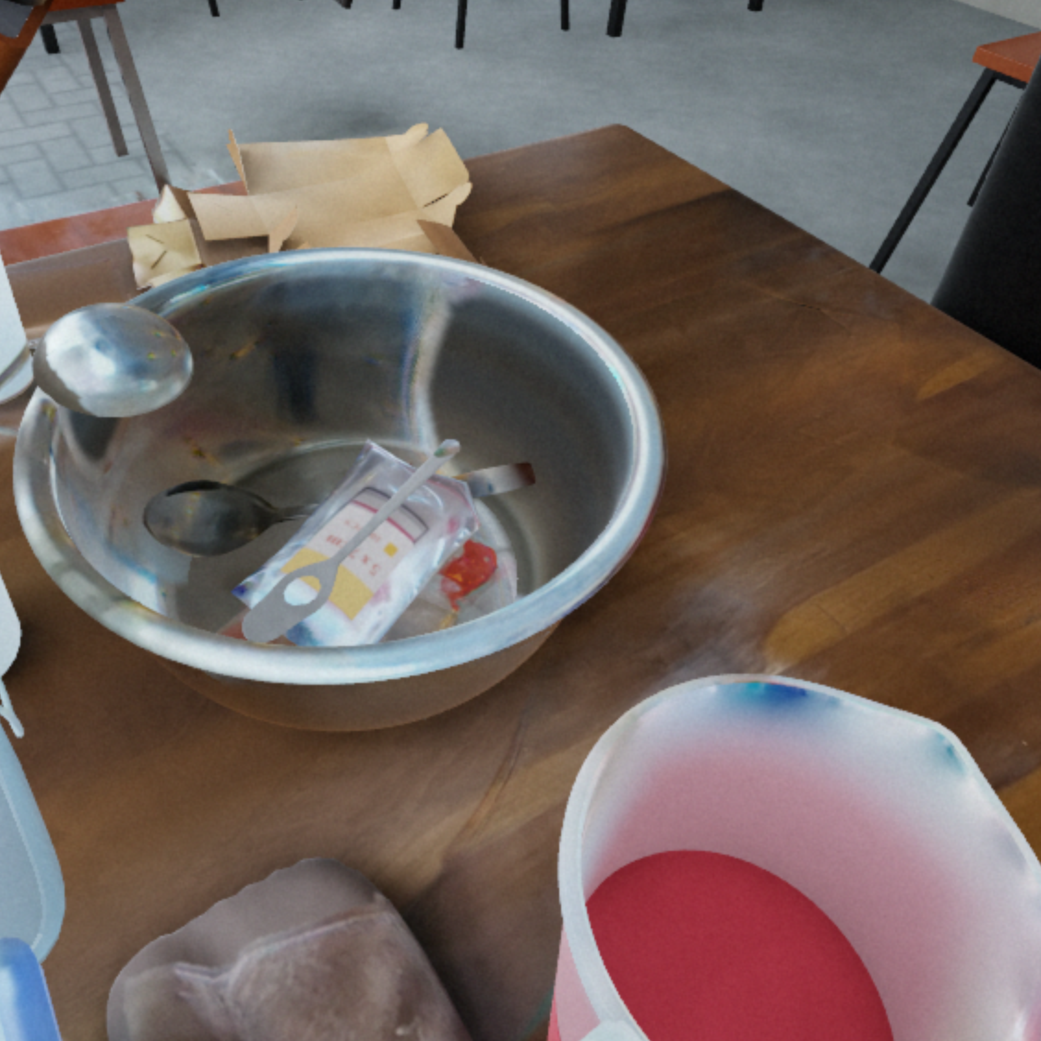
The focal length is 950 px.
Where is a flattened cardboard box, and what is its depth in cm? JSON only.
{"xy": [301, 191], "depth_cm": 70.6}
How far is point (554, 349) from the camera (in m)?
0.447
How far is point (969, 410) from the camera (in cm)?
56.3
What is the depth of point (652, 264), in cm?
67.6
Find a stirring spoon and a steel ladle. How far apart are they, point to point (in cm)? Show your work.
Stirring spoon: pixel (266, 624), depth: about 39.8 cm
Steel ladle: pixel (119, 375), depth: about 37.9 cm
Difference in the image plane: about 11.8 cm
Depth difference = 39.8 - 37.9 = 1.9 cm
Total distance = sqrt(difference in the image plane^2 + depth difference^2) = sqrt(11.8^2 + 1.9^2) = 12.0 cm
